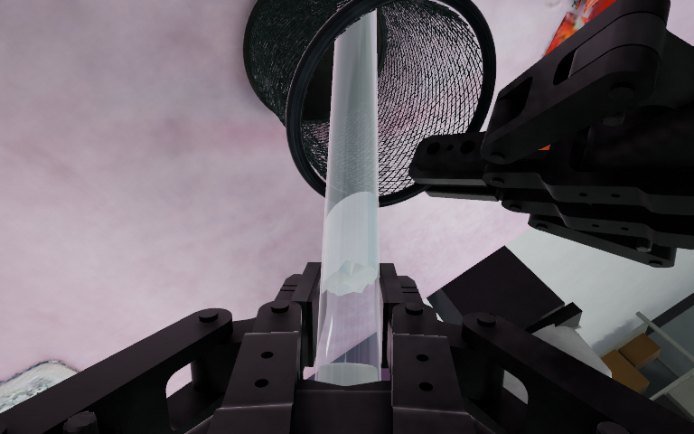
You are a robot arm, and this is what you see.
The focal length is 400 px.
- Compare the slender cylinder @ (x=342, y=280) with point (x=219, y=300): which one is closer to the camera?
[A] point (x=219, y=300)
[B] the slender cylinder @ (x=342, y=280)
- [B] the slender cylinder @ (x=342, y=280)
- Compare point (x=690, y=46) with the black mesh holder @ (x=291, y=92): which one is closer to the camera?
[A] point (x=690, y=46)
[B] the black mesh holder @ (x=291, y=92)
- [A] point (x=690, y=46)
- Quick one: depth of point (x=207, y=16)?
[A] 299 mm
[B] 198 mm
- [B] 198 mm
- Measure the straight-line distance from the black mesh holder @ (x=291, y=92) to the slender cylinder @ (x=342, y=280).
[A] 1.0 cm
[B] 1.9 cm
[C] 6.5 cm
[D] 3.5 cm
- [C] 6.5 cm
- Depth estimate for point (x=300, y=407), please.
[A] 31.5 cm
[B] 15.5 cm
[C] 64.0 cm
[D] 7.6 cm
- [D] 7.6 cm
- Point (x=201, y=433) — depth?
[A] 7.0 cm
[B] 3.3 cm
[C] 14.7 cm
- [A] 7.0 cm
